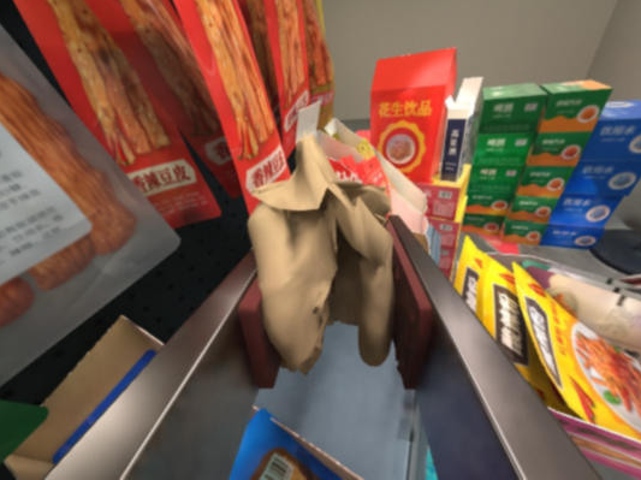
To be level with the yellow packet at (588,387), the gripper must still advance 4.8 centimetres.
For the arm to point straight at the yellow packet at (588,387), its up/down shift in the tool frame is 15.6 centimetres down.
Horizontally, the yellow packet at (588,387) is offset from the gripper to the right.
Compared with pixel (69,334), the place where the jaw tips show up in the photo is higher.
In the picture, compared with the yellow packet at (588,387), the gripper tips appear higher.
